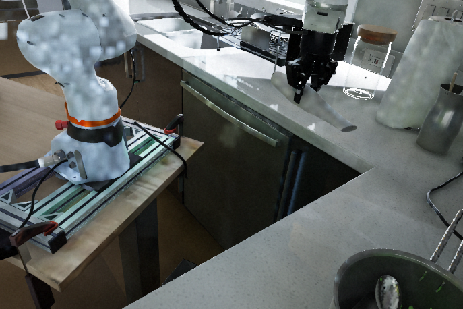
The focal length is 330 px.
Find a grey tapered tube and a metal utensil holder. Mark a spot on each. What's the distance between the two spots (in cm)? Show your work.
Grey tapered tube: pixel (316, 106), depth ≈ 75.2 cm
Metal utensil holder: pixel (437, 121), depth ≈ 81.5 cm
Offset in the image plane ≈ 31.3 cm
Depth offset = 81.5 - 75.2 = 6.3 cm
Distance = √(offset in the image plane² + depth offset²) = √(31.3² + 6.3²) = 31.9 cm
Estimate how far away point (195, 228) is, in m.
1.798
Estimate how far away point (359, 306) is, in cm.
42.1
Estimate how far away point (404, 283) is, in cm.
43.3
